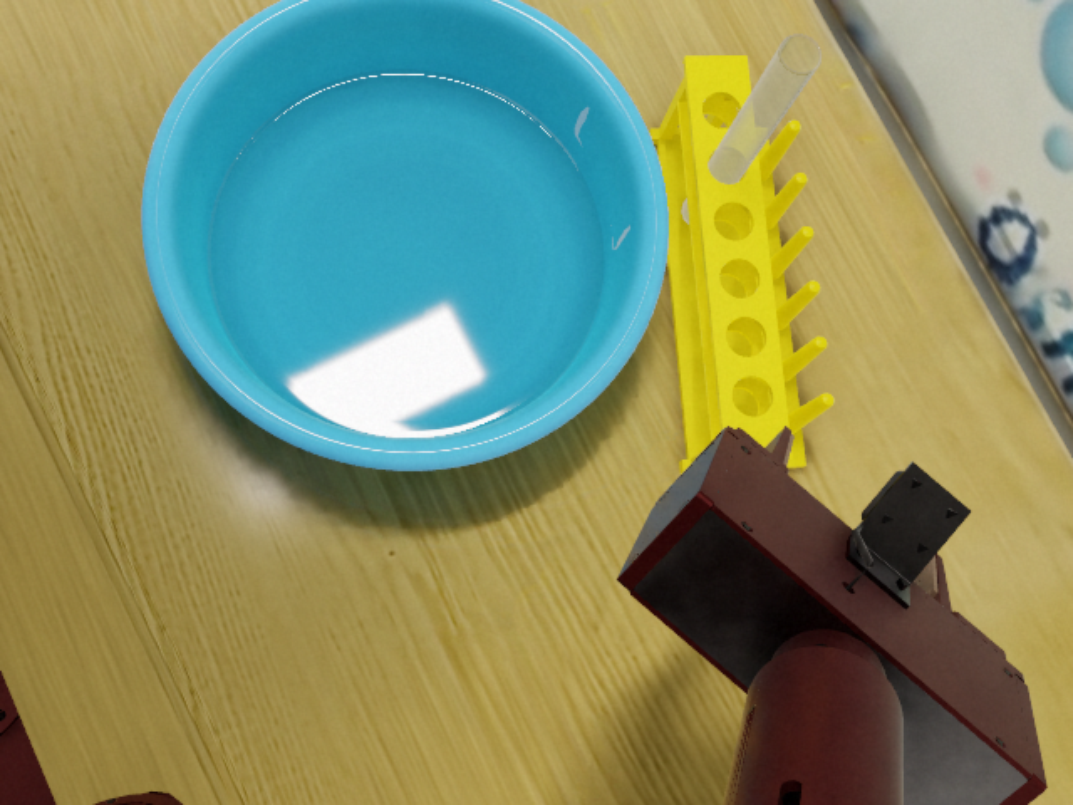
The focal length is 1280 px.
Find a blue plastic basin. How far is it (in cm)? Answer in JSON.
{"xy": [487, 228], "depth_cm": 72.9}
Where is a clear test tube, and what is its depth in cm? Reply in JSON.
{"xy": [782, 93], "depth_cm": 58.1}
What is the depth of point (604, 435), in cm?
73.0
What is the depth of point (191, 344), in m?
0.63
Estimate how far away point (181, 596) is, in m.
0.68
